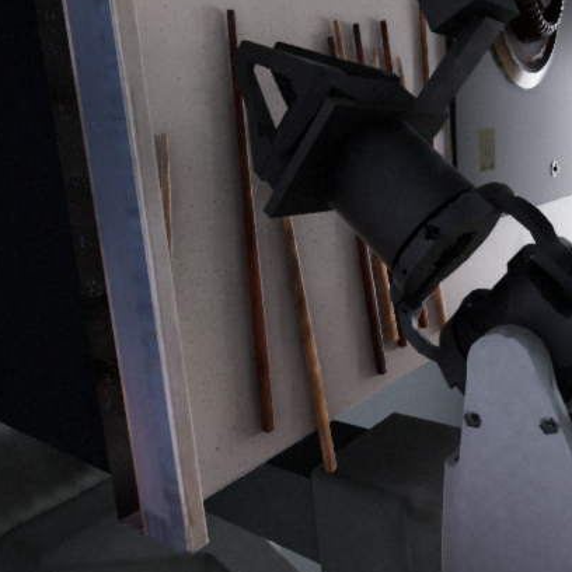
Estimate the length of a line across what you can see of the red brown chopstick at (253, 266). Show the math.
Physical span ≈ 26.2 cm
Edges: (230, 9), (268, 433)
Apparent span = √((268 - 230)² + (433 - 9)²) = 426 px
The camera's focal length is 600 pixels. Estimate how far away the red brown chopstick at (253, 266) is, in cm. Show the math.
Distance = focal length × physical span / apparent span = 600 × 26.2 / 426 = 36.9 cm
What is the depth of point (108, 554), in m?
0.82
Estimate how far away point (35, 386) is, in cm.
38.3
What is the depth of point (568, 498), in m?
0.22
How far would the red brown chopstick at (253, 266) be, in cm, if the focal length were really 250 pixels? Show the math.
Distance = focal length × physical span / apparent span = 250 × 26.2 / 426 = 15.4 cm
